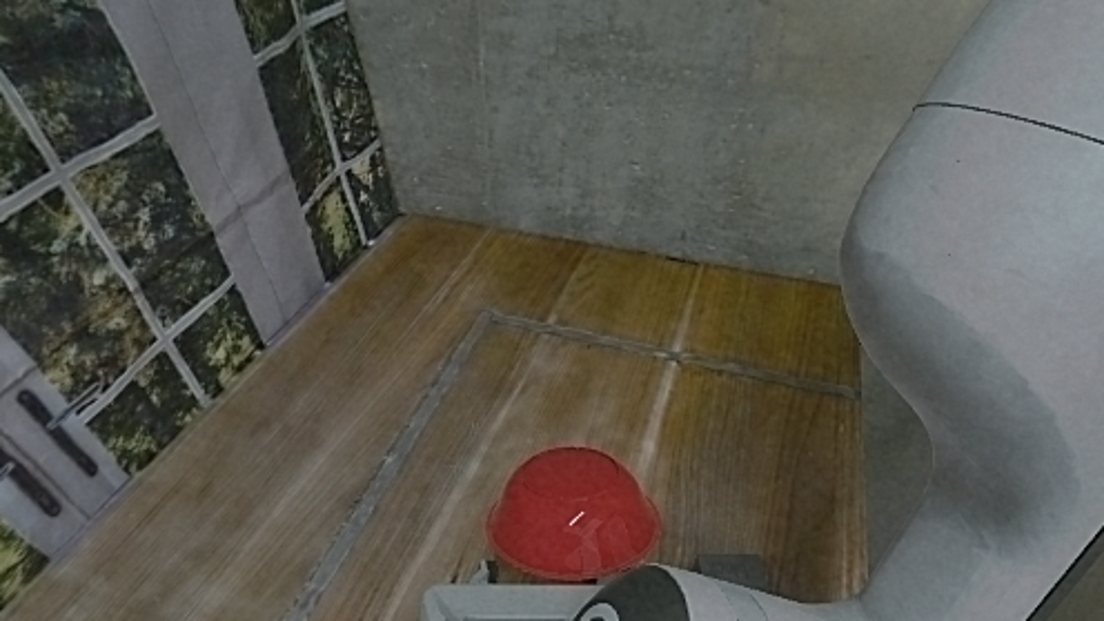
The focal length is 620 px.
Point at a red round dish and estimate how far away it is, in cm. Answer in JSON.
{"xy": [573, 537], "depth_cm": 51.0}
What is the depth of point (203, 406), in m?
0.751
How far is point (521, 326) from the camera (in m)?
0.845
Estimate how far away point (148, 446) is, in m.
0.691
